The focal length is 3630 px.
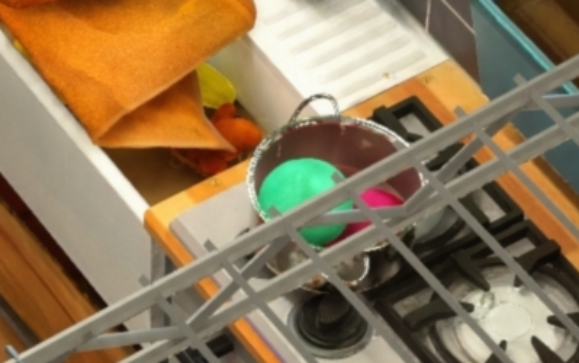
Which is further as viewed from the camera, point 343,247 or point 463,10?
point 463,10

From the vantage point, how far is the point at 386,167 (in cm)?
102.5

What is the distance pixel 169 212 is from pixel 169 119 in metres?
0.114

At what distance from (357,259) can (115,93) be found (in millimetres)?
284

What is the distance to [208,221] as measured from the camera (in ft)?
8.593

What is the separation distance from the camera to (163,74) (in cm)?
272.2

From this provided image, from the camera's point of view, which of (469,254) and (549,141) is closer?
(549,141)

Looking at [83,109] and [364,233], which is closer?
[364,233]

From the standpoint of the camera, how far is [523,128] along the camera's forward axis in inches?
103.66

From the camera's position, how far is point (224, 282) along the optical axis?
259.0cm

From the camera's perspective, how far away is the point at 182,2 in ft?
9.015

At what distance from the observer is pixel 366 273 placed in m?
2.493

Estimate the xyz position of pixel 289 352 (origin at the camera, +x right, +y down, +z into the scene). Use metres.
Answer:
(0.000, 0.119, 2.547)

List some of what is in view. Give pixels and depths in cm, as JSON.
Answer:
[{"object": "orange cloth", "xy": [83, 6], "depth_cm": 273.5}]

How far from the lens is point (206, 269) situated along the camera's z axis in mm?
1000

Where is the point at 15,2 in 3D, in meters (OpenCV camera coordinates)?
(-0.205, -0.134, 2.710)

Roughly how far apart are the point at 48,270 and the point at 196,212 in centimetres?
32.6

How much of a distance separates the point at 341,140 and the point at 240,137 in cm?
17.7
